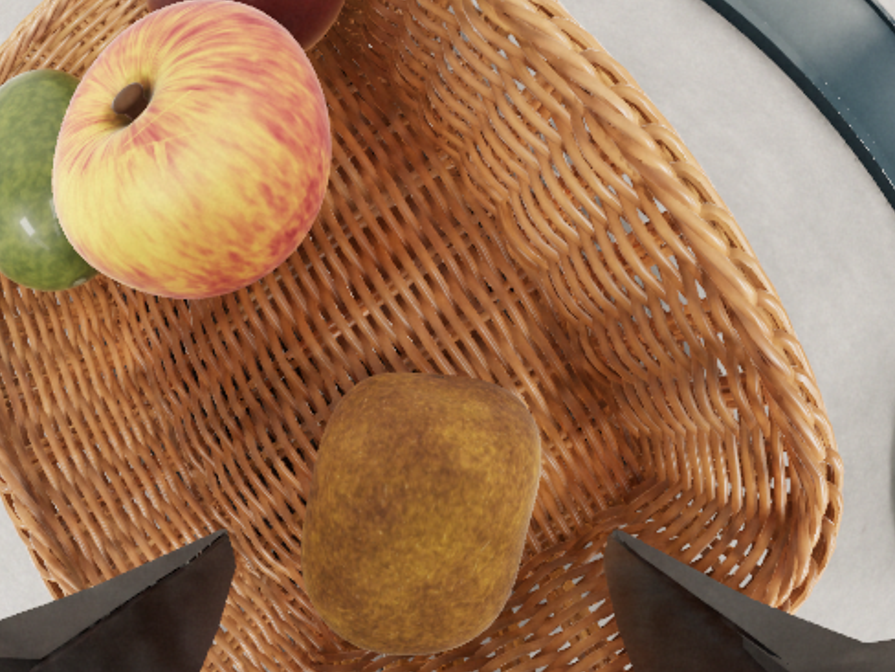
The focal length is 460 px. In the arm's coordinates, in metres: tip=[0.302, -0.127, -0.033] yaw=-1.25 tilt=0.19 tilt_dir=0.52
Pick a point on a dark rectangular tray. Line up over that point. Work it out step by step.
Dark rectangular tray: pixel (741, 4)
Spot straight below the gripper: (427, 506)
Offset right in the image ≈ 0.141 m
Offset up in the image ≈ 0.211 m
Image right, in the arm's axes = (cos(yaw), sin(yaw)) = (cos(-1.25), sin(-1.25)) = (0.315, -0.949)
Image up, in the arm's axes = (-sin(yaw), cos(yaw)) = (0.949, 0.315)
Move = offset right × image right + offset up × image up = 0.141 × (0.315, -0.949) + 0.211 × (0.949, 0.315) = (0.245, -0.067) m
New position = tip + move = (0.302, -0.127) + (0.245, -0.067) = (0.547, -0.194) m
Length of the move = √(0.245² + (-0.067)²) = 0.254 m
Already lined up (within 0.02 m)? 0.254 ≥ 0.02, so no
